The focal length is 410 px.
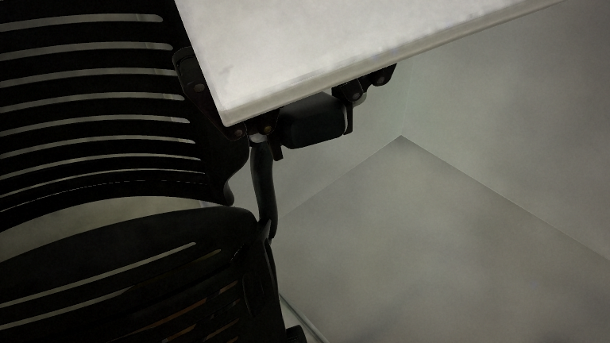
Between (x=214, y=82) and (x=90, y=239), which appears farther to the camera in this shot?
(x=90, y=239)

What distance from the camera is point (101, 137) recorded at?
689 mm

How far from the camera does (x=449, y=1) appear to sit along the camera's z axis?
0.12 meters

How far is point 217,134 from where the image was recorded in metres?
0.42

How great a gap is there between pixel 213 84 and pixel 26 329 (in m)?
0.59

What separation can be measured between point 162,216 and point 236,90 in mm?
562

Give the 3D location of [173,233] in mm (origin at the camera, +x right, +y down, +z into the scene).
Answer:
(-197, 92, 609)

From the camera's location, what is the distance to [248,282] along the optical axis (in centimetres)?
51.7

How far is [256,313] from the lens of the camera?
1.610ft

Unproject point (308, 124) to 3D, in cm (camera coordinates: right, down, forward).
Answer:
(0.2, -3.0, 26.1)

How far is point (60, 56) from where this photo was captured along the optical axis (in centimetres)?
40.4

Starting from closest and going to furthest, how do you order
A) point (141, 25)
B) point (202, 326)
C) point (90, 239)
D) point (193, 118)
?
1. point (141, 25)
2. point (193, 118)
3. point (202, 326)
4. point (90, 239)

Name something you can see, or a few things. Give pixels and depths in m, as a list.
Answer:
- black chair (137, 242): 0.610 m

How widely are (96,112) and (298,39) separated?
1.303 ft

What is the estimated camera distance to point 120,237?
610 millimetres

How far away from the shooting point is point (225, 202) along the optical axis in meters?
0.52

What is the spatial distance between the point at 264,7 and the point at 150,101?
348mm

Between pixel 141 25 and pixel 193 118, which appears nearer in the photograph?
pixel 141 25
